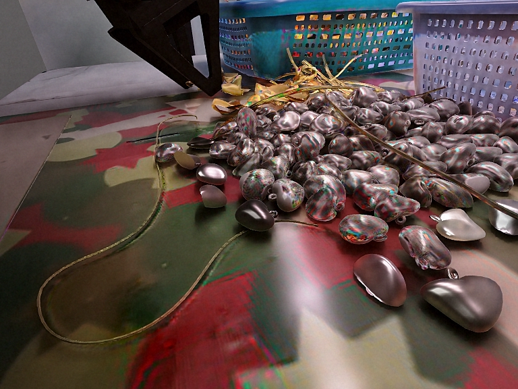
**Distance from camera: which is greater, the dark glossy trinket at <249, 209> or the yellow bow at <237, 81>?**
yellow bow

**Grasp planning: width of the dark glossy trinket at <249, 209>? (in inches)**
0.6

